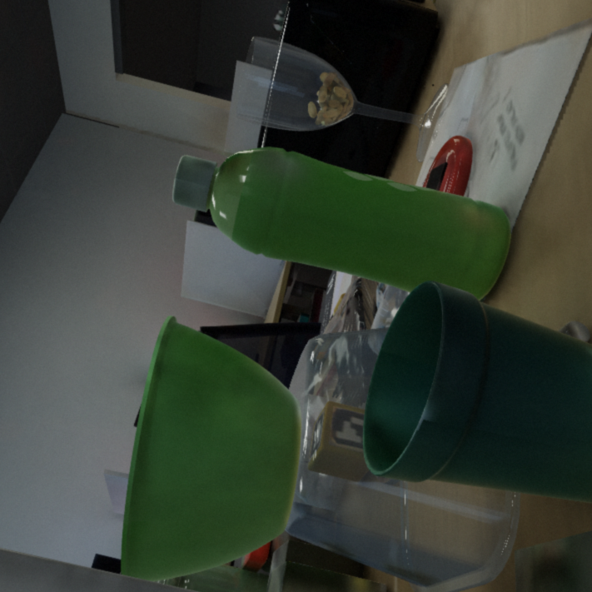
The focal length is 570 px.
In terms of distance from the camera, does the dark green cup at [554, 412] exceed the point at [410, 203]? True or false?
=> false
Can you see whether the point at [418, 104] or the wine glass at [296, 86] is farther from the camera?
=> The point at [418, 104] is deeper.
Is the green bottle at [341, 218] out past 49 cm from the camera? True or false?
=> false
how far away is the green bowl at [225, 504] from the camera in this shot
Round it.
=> That's 25 cm.
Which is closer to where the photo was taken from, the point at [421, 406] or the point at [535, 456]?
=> The point at [535, 456] is closest.
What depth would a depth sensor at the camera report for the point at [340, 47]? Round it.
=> 72 cm.
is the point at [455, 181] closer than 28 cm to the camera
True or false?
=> false
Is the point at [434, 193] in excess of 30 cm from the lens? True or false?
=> true
